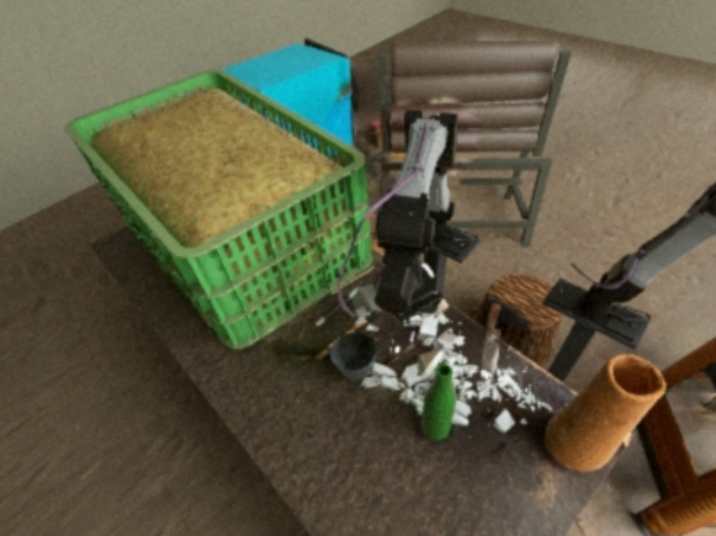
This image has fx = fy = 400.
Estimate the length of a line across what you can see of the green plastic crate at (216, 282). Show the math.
Physical size ≈ 52.9 cm
Opposite edges: (142, 245), (320, 126)
Size in the image = sqrt((320 - 142)^2 + (245 - 126)^2) = 214 px
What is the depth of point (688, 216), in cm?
69.0
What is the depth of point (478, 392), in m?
0.837
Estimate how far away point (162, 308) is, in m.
1.006
